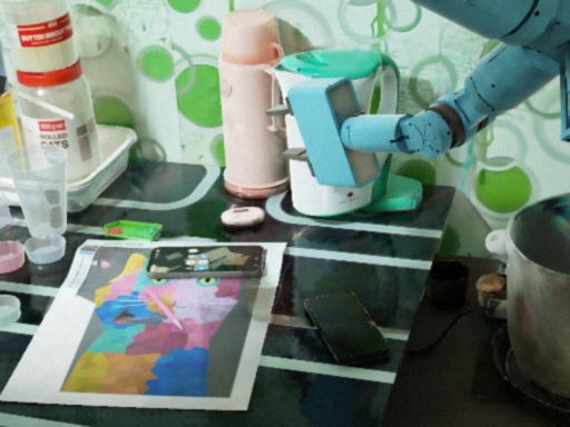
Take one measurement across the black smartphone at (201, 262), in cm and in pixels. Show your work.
Physical span ≈ 16.6 cm
Edge pixels: (148, 263), (263, 261)
Span in the image = √((263 − 148)² + (263 − 261)²) = 115 px
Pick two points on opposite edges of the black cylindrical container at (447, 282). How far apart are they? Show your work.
Physical span ≈ 8.2 cm
Edge pixels: (444, 310), (451, 260)
Span in the image = √((451 − 444)² + (310 − 260)²) = 50 px
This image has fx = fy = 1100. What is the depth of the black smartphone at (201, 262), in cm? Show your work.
Distance from the camera = focal length × physical span ÷ span in the image = 1100 × 16.6 ÷ 115 = 158.8 cm
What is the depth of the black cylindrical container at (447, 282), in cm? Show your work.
Distance from the camera = focal length × physical span ÷ span in the image = 1100 × 8.2 ÷ 50 = 180.4 cm
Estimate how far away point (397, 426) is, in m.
1.448
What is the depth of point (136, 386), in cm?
134.2
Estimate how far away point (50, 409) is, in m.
1.311
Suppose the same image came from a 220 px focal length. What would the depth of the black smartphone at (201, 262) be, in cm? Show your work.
Distance from the camera = focal length × physical span ÷ span in the image = 220 × 16.6 ÷ 115 = 31.8 cm
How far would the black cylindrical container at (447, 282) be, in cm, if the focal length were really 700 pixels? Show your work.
Distance from the camera = focal length × physical span ÷ span in the image = 700 × 8.2 ÷ 50 = 114.8 cm
